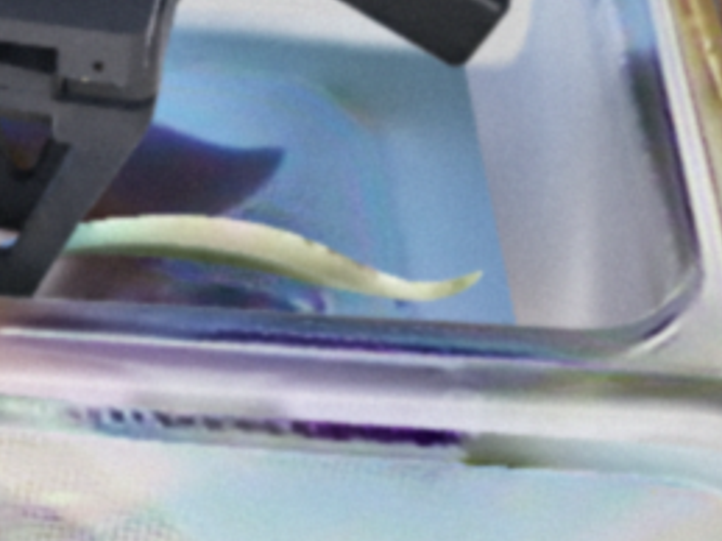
farther item, the spot at (522,23) vs the spot at (578,349):
The spot at (522,23).
range the spot at (522,23) to the thin curved strip located at (143,235):
15.1 centimetres.
distance camera to the spot at (57,327):
110.3 centimetres.
distance from the spot at (57,327) to the spot at (363,26):
24.8 centimetres.
